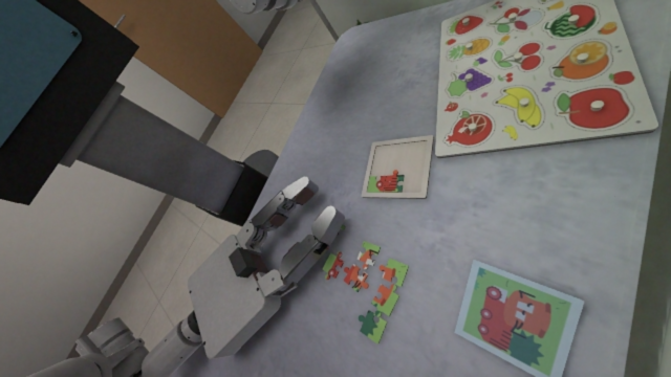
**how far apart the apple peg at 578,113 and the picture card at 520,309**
241 mm

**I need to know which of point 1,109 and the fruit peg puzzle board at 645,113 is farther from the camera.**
point 1,109

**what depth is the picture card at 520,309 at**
273 mm

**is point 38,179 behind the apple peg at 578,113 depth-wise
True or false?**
true

